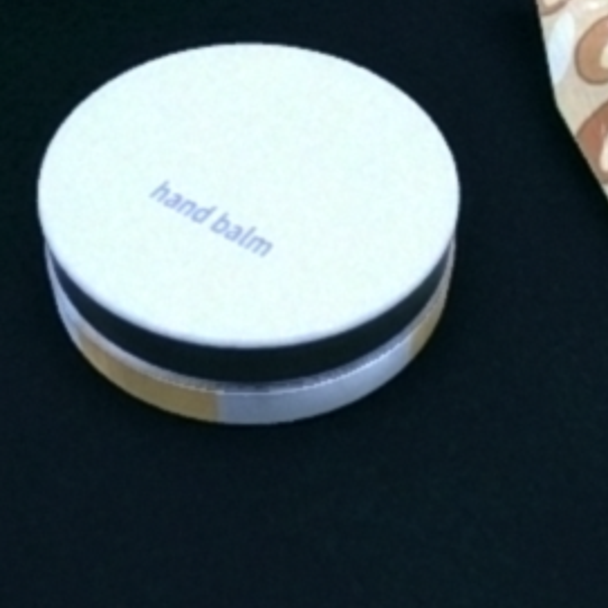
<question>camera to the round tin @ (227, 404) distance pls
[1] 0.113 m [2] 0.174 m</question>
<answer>[2] 0.174 m</answer>
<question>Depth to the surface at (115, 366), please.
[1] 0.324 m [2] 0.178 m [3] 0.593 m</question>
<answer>[2] 0.178 m</answer>
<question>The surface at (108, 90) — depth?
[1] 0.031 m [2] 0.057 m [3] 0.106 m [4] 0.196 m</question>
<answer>[4] 0.196 m</answer>
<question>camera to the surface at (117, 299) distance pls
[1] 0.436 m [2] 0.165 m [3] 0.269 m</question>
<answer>[2] 0.165 m</answer>
